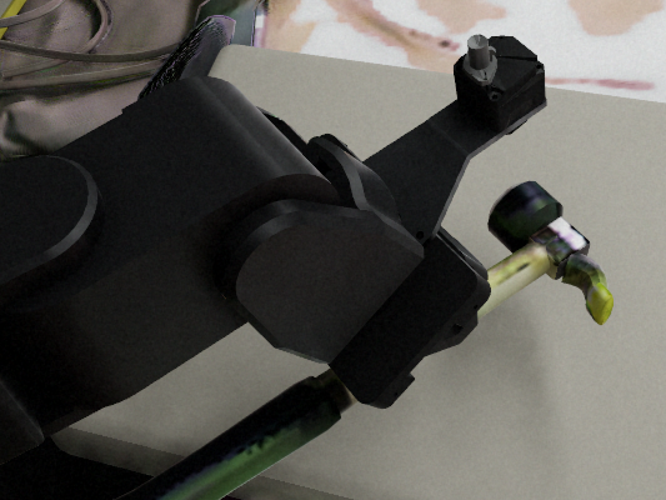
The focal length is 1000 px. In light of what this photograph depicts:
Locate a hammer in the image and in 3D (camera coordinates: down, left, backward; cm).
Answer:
(259, 435), at (8.0, 3.2, -43.3)

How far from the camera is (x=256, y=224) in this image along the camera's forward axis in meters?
0.30

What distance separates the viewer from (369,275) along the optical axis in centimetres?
34.1

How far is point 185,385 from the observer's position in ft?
1.75

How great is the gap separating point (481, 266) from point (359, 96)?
0.31 meters

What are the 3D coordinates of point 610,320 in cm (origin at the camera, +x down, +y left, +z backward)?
(3.8, -14.9, -54.3)

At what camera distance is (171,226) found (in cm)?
28.8

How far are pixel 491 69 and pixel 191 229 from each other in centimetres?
14.0

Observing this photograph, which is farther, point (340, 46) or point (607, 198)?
point (340, 46)

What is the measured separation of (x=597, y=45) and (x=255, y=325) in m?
0.51

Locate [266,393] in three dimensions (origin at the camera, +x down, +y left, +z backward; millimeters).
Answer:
(75, 35, -527)

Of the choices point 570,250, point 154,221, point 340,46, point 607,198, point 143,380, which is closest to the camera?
point 154,221

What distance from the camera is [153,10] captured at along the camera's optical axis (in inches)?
39.40

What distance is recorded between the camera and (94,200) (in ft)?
0.93

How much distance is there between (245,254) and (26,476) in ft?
2.74

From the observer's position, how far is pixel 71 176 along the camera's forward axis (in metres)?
0.29

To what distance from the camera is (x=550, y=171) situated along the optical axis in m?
0.62

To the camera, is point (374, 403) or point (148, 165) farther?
point (374, 403)
